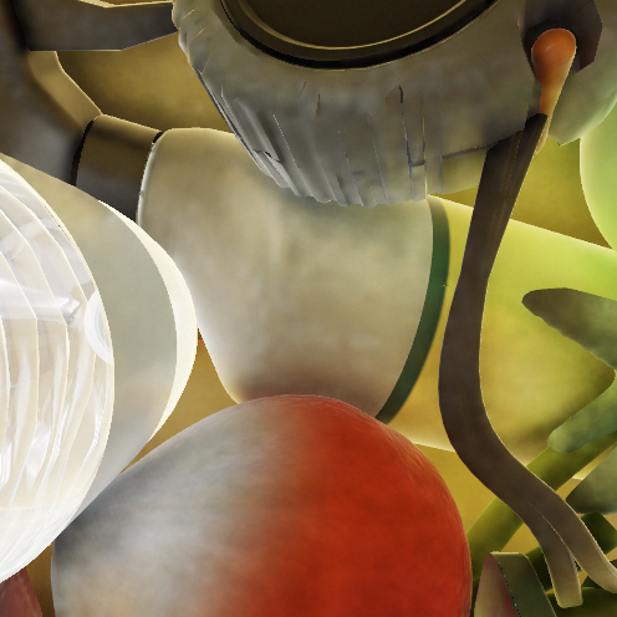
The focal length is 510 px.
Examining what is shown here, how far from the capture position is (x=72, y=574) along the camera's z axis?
0.264 ft

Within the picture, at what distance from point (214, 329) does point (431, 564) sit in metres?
0.065

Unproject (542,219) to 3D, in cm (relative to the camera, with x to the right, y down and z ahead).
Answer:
(7.1, -2.7, 15.9)

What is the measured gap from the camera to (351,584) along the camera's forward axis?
7.1 cm

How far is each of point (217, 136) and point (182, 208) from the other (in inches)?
0.79

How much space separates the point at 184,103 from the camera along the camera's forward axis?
0.140 m

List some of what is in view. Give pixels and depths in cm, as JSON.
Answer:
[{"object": "measuring tape", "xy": [514, 32], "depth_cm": 6.9}, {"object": "plush radish", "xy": [259, 551], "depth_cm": 7.3}]

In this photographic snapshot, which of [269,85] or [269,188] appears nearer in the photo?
[269,85]

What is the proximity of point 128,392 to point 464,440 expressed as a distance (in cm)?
5.5

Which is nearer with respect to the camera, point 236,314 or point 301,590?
point 301,590

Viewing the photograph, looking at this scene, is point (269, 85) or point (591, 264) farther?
point (591, 264)

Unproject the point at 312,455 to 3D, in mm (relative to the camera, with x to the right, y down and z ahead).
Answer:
(1, 25, 83)

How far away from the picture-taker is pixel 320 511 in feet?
0.248

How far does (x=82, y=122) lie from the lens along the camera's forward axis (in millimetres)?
119

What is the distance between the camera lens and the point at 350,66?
7.4cm

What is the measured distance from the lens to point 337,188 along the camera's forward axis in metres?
0.094

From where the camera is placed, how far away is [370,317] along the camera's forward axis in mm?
105

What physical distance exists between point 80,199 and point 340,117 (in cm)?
4.1
